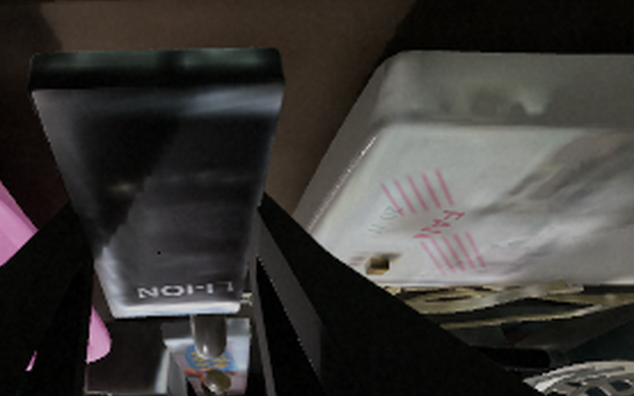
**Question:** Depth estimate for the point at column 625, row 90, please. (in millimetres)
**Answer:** 170

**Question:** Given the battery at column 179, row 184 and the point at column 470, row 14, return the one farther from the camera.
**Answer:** point at column 470, row 14

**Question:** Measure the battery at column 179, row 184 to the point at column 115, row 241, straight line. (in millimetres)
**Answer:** 25

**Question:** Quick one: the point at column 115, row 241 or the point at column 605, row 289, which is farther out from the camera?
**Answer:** point at column 605, row 289

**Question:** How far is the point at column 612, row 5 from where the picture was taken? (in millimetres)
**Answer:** 170

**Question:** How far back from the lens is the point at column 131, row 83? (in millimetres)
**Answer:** 68

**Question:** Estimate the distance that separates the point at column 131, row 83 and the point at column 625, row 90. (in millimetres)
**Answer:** 148

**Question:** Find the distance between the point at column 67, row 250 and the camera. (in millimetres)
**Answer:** 83

